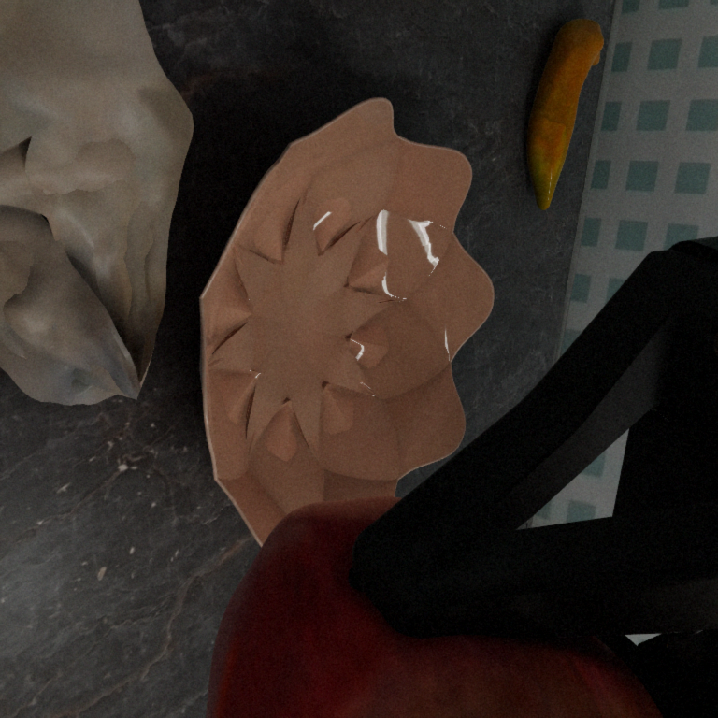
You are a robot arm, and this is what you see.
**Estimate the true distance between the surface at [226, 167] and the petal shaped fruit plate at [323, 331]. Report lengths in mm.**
122 millimeters

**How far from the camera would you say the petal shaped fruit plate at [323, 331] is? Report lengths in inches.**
19 inches

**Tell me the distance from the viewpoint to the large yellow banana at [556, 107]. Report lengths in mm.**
655 millimeters

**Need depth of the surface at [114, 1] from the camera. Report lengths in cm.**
30 centimeters

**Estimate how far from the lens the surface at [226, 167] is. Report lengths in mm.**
418 millimeters

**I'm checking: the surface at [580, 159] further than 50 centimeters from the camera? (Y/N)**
Y

